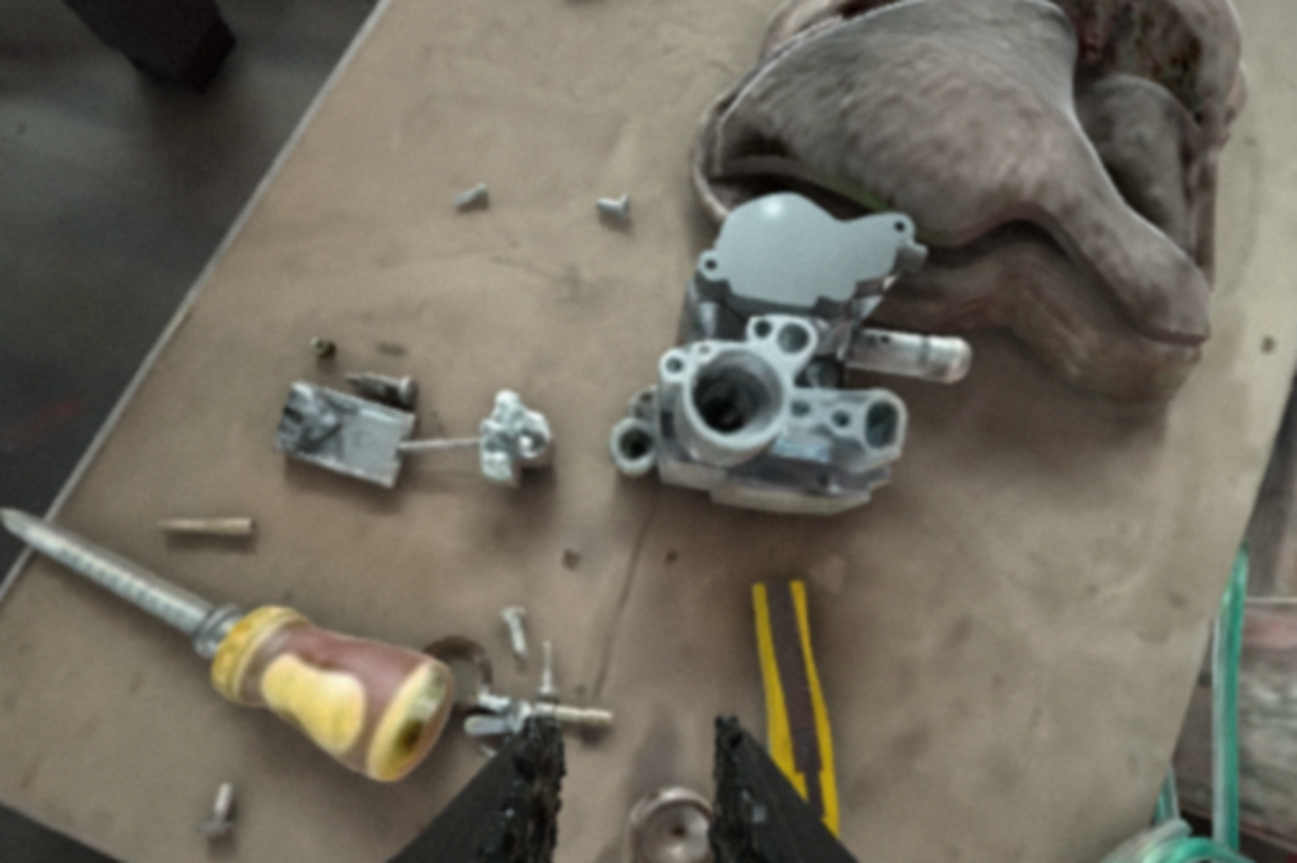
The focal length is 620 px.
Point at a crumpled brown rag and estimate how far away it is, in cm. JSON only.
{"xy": [1019, 93], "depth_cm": 15.5}
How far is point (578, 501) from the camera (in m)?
0.195
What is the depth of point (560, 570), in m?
0.192
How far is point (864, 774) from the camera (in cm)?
18.7
